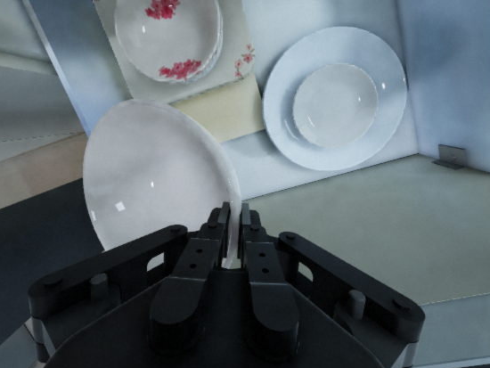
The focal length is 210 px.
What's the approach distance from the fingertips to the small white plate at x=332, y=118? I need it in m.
0.279 metres.
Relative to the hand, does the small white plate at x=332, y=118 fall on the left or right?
Right.
